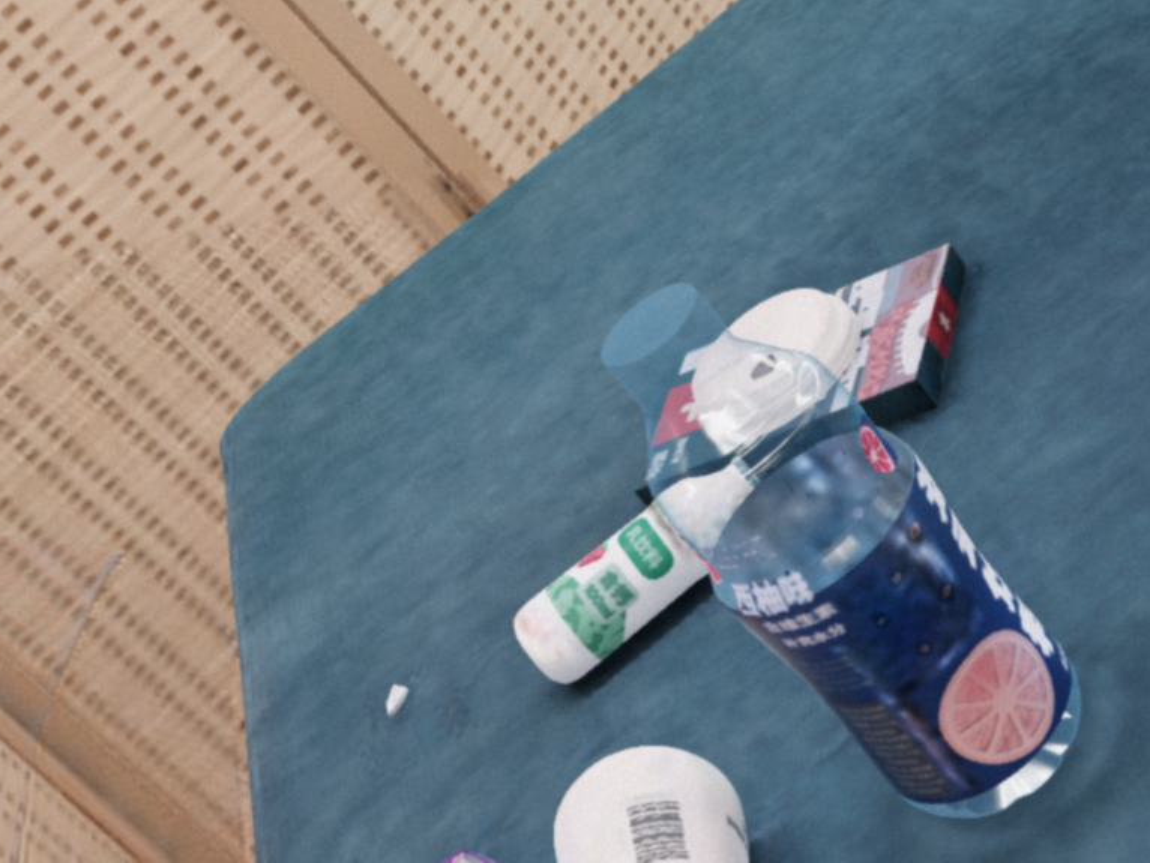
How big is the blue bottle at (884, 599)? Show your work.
True size ≈ 19.5 cm
Opposite edges: (623, 316), (1049, 777)
Apparent size = √((1049 − 623)² + (777 − 316)²) = 628 px
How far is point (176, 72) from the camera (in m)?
1.464
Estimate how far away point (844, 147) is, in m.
1.074
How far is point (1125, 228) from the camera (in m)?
0.843
